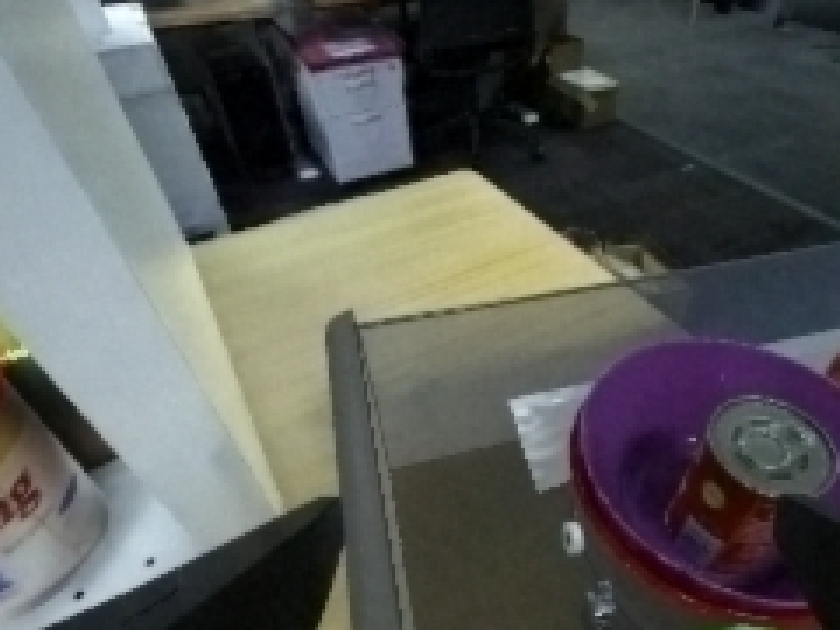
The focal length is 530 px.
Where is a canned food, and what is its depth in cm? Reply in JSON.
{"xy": [729, 488], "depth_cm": 23.4}
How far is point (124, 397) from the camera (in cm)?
19.0
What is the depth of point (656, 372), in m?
0.326
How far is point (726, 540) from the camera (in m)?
0.259
